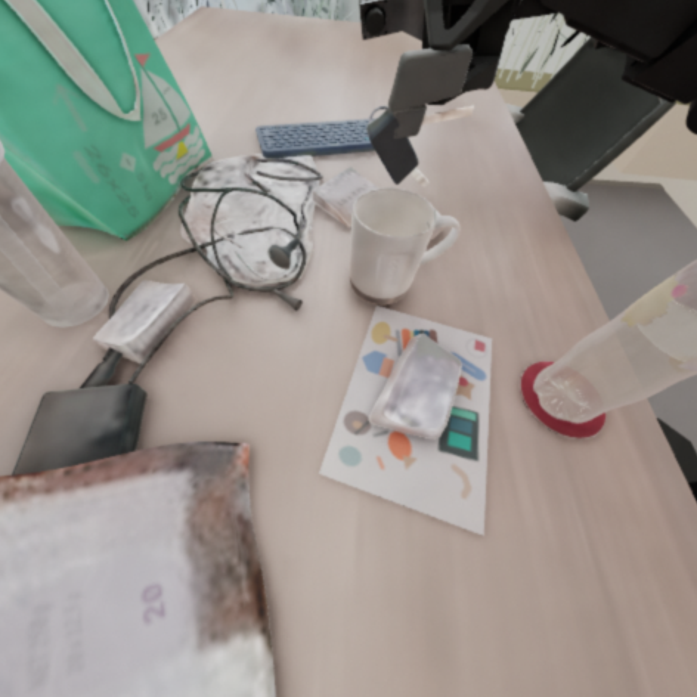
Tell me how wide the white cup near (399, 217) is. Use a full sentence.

The width across the white cup near (399, 217) works out to 12.1 cm.

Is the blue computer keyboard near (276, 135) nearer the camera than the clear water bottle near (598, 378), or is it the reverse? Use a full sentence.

Comparing the blue computer keyboard near (276, 135) and the clear water bottle near (598, 378), the smaller distance from the camera belongs to the clear water bottle.

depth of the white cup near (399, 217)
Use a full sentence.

Measured from the camera, the white cup near (399, 217) is 36.7 cm away.

